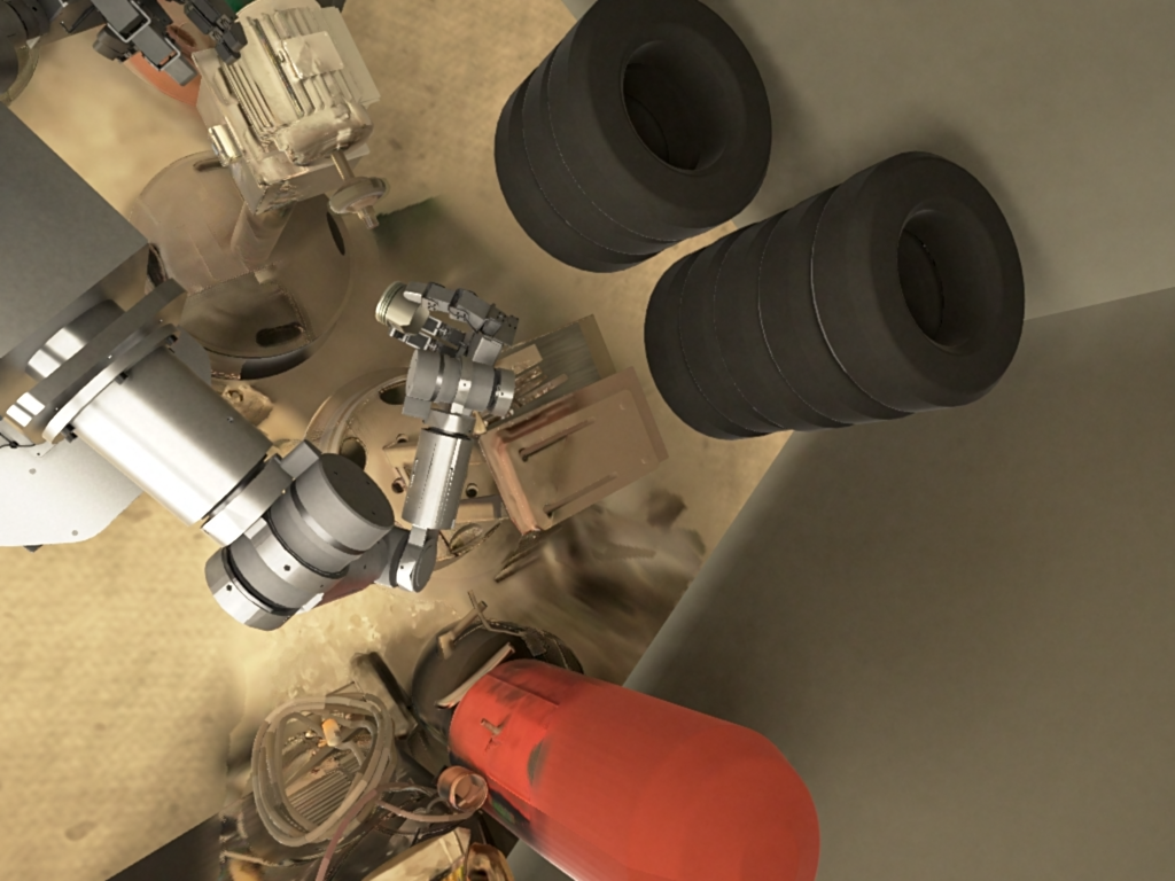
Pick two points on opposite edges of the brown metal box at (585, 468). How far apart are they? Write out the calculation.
Actual size ~ 18.1 cm
Edges: (561, 417), (599, 499)
Size in the image = sqrt((599 - 561)**2 + (499 - 417)**2) = 90 px
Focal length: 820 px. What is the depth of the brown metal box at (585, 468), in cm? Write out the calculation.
Depth = focal length * actual size / size in the image = 820 * 18.1 / 90 = 164.9 cm
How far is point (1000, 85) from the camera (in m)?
2.318
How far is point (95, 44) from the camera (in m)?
1.034
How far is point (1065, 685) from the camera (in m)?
1.757
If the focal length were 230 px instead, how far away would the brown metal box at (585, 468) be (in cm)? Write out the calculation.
Depth = focal length * actual size / size in the image = 230 * 18.1 / 90 = 46.3 cm
